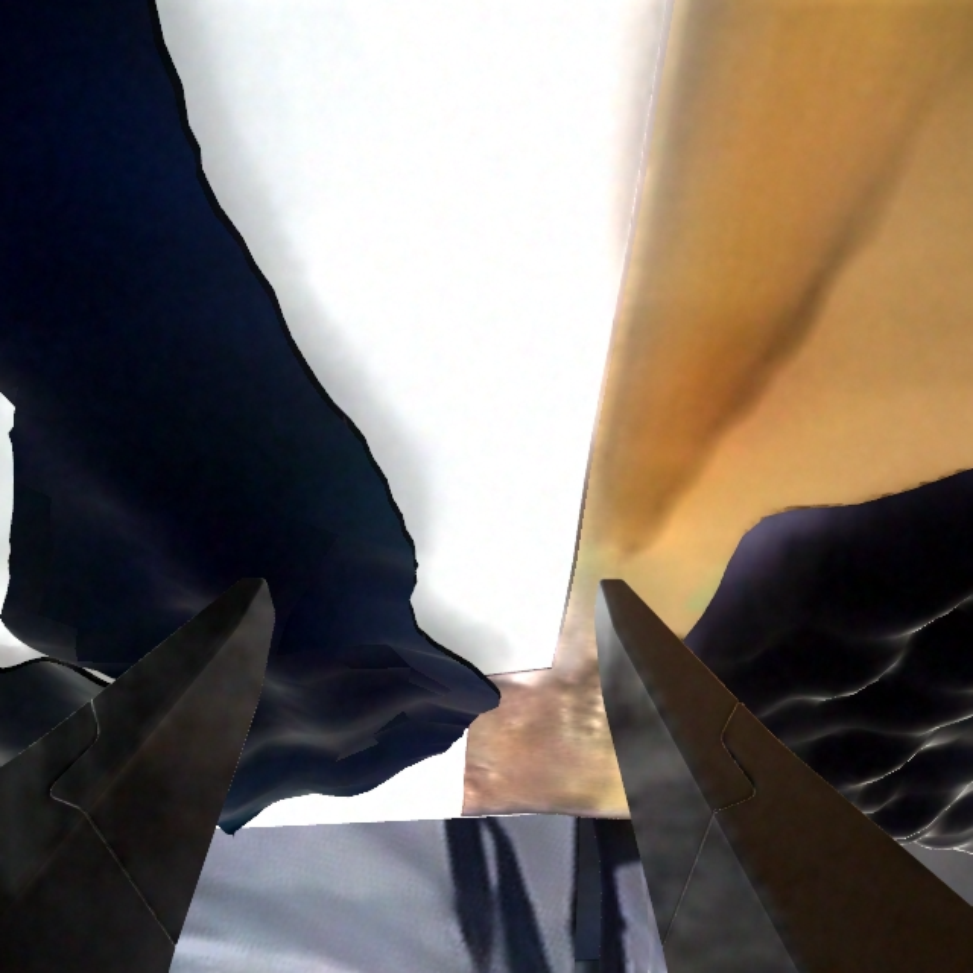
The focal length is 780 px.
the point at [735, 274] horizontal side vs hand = Right
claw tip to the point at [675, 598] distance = 0.068 m
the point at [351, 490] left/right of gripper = Left
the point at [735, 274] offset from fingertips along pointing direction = 0.014 m
